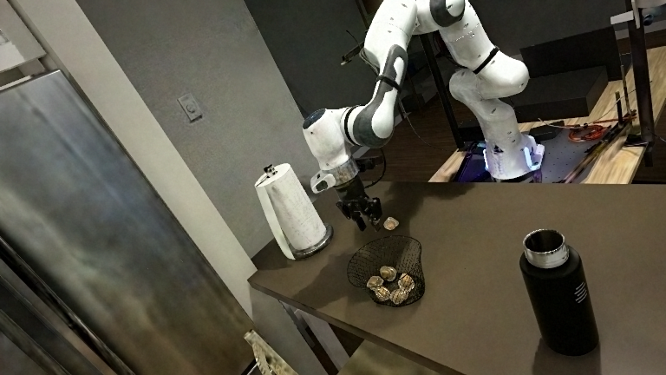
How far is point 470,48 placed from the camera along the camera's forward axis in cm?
109.9

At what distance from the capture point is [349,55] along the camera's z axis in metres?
1.534

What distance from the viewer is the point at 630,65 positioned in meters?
1.666

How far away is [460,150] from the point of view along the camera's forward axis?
169.8cm

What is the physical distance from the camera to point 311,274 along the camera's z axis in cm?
122.6

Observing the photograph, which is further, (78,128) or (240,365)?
(240,365)

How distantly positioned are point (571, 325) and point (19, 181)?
1215mm

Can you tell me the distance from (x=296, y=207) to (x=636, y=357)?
0.924m

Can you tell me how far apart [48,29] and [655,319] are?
4.906 feet

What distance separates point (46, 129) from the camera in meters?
0.952

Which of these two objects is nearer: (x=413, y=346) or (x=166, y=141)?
(x=413, y=346)

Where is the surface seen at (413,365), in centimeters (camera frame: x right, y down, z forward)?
(23.8, 53.0, 112.2)

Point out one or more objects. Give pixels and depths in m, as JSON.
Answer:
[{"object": "white paper towel roll", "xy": [293, 207], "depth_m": 1.264}, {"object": "black water bottle", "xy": [553, 260], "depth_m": 0.582}, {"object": "black rectangular panel", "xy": [540, 64], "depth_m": 1.755}, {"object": "silver paper towel holder", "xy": [327, 240], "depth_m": 1.327}, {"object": "black wire basket", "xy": [422, 283], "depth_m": 0.931}, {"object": "orange cord", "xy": [597, 134], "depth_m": 1.305}]

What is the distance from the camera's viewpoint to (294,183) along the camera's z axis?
1.260 m

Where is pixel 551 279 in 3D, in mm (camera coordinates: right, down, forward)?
(339, 143, 586)

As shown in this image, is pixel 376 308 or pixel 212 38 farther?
pixel 212 38

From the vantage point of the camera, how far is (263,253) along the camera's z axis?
1499 mm

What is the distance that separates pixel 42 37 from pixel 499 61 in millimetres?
1270
